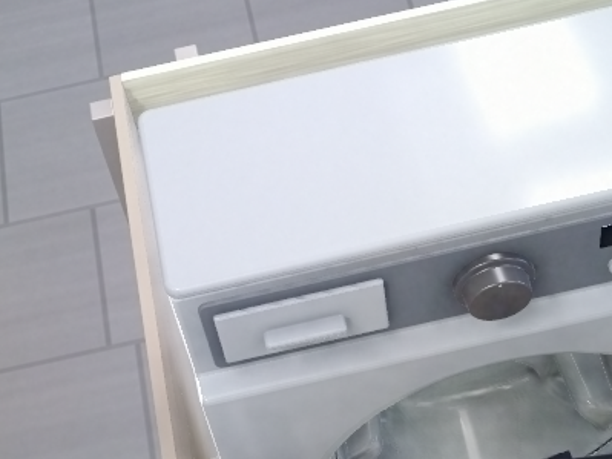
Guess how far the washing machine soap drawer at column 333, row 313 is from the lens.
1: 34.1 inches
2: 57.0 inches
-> 1
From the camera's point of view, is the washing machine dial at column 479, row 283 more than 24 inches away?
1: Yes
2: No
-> 1
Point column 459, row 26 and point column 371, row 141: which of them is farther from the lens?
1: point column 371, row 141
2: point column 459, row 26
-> 2
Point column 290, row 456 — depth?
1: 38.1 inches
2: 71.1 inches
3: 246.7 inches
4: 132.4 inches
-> 1
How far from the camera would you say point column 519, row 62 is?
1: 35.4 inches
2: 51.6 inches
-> 1
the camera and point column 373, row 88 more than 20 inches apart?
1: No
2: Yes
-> 2
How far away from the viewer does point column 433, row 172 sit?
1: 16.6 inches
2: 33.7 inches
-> 2
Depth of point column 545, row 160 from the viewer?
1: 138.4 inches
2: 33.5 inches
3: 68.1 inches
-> 2
